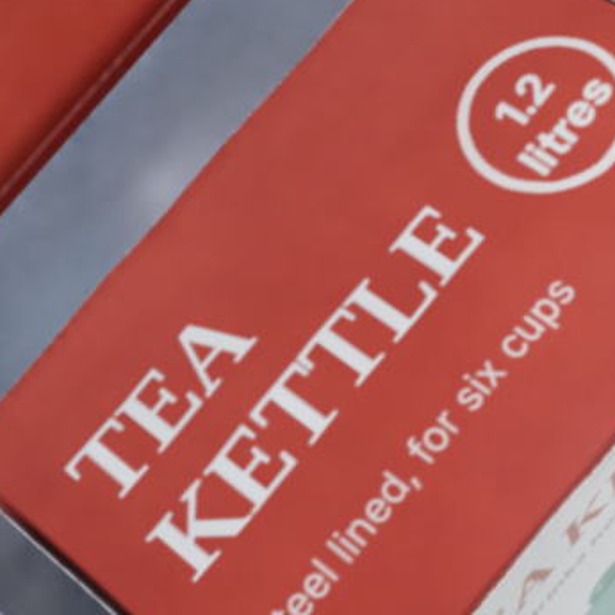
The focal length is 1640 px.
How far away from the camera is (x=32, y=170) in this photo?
29.1cm

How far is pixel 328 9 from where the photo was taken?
0.663 meters

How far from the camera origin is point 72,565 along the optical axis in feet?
1.065

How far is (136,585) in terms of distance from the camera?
319mm

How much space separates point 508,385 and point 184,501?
6.8 cm

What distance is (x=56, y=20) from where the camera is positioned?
0.904 feet

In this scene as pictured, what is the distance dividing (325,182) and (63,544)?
92 mm

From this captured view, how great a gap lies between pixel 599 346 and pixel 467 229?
0.037 meters

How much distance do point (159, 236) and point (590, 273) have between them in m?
0.092

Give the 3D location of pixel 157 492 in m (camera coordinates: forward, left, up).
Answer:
(0.327, 0.030, -0.037)

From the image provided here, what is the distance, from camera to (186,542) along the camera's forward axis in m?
0.321

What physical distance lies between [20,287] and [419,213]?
0.339 meters

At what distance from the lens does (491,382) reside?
317mm

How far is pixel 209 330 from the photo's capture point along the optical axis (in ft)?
1.107

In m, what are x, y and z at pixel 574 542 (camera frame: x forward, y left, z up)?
(0.325, -0.053, -0.047)

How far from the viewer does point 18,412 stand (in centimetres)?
34.2

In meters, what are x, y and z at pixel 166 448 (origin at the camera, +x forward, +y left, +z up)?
(0.330, 0.028, -0.028)

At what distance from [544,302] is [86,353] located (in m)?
0.096
